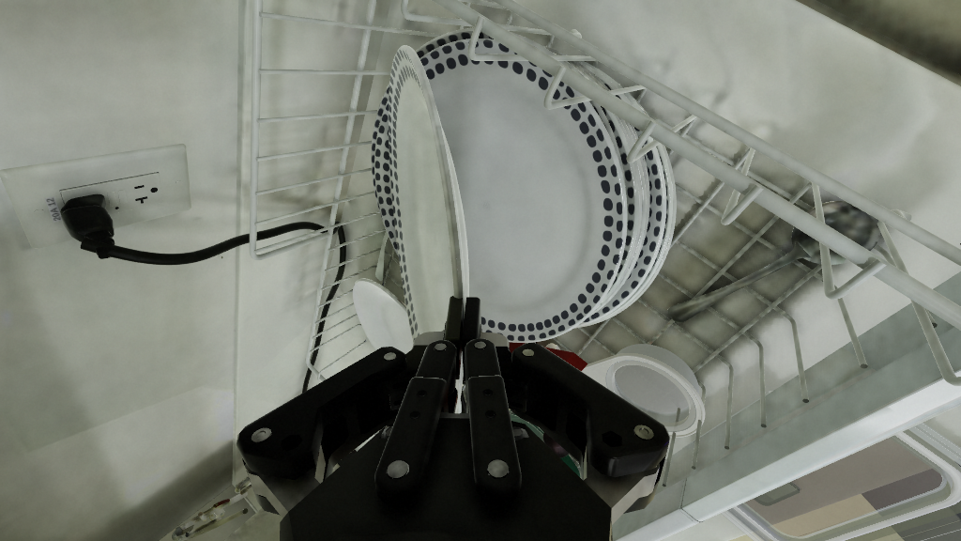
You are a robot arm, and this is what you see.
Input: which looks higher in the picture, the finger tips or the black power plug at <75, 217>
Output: The black power plug at <75, 217> is higher in the picture.
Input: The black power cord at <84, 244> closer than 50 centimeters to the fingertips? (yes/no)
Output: yes
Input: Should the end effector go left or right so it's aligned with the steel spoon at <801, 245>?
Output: Pretty sure it's right.
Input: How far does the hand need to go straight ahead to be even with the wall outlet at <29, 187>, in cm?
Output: About 11.8 centimeters, forward only.
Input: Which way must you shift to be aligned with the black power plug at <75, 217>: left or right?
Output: Hmm, left.
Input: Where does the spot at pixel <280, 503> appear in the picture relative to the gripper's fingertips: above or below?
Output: The spot at pixel <280, 503> appears below the gripper's fingertips in the picture.
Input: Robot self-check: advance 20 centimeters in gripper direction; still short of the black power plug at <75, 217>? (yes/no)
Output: no
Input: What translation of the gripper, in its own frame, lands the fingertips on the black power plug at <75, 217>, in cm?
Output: Go 29.5 centimeters to the left, 1.0 centimeters up and 12.1 centimeters forward.
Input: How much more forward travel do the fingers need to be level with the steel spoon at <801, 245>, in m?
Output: 0.102 meters.
